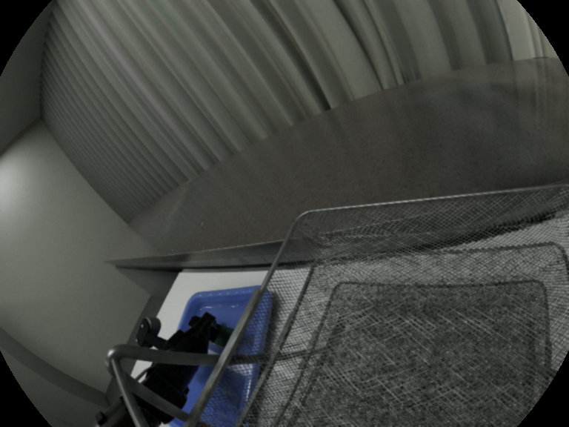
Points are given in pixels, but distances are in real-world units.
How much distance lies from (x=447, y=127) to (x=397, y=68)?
41.8 centimetres

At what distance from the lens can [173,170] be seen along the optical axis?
1.278m

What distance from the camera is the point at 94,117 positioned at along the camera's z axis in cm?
109.2

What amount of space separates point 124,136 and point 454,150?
1722 millimetres

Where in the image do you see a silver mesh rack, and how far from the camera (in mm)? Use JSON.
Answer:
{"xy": [121, 353], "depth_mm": 83}

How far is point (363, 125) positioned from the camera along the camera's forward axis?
1.620 feet

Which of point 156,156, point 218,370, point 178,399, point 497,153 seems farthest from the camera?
point 156,156

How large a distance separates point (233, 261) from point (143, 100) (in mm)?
1065

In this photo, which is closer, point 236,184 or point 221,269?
point 221,269

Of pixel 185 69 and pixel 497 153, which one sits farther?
pixel 185 69

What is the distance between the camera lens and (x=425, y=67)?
20.00 inches

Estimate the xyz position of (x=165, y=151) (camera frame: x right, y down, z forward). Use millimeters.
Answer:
(-729, -379, 1160)

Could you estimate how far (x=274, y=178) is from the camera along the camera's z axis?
0.544 metres

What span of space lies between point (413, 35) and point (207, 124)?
0.958 meters

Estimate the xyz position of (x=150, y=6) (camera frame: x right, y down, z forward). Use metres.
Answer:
(-0.586, -0.907, 0.506)

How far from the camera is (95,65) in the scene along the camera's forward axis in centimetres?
76.7

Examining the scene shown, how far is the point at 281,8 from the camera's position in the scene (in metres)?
0.505

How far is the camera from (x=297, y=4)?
1.572 ft
